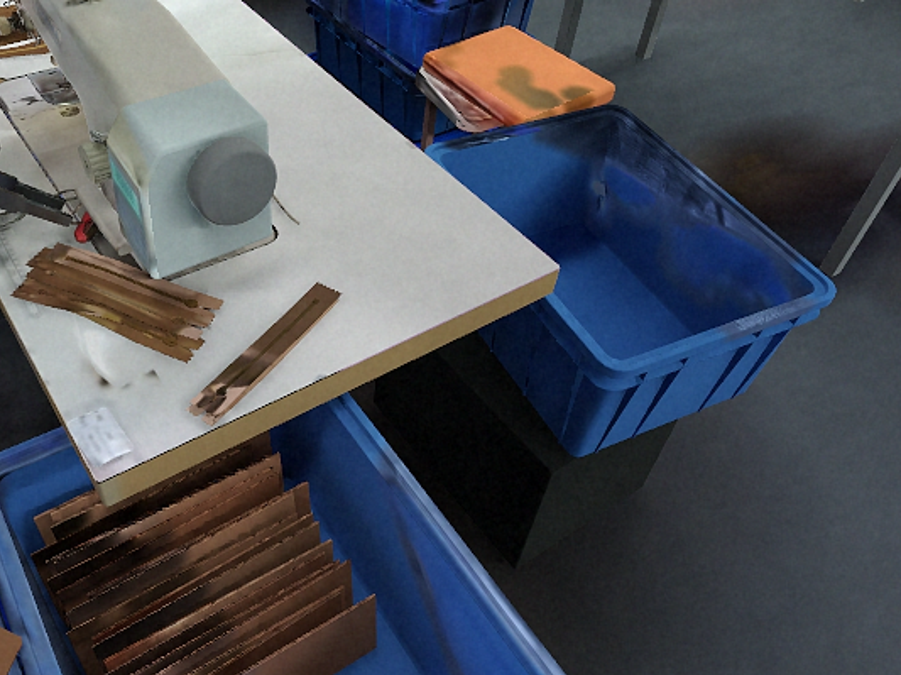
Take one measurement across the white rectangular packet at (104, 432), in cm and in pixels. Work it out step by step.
Actual size ≈ 3.7 cm
Opposite edges: (81, 448), (118, 424)
Apparent size = sqrt((118 - 81)^2 + (448 - 424)^2) = 44 px
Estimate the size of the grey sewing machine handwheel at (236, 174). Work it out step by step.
Actual size ≈ 7.6 cm
Opposite edges: (199, 212), (263, 149)
Apparent size = sqrt((263 - 199)^2 + (212 - 149)^2) = 90 px
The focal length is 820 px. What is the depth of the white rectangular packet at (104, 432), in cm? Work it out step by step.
Depth = focal length * actual size / apparent size = 820 * 3.7 / 44 = 69.0 cm
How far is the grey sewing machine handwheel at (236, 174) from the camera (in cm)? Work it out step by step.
Depth = focal length * actual size / apparent size = 820 * 7.6 / 90 = 69.2 cm
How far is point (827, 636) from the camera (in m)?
1.441
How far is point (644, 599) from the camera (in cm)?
147.2
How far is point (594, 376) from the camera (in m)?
1.136
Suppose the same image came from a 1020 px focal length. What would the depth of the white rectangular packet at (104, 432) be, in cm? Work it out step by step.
Depth = focal length * actual size / apparent size = 1020 * 3.7 / 44 = 85.8 cm
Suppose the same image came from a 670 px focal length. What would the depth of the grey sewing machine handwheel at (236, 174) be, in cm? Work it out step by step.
Depth = focal length * actual size / apparent size = 670 * 7.6 / 90 = 56.6 cm
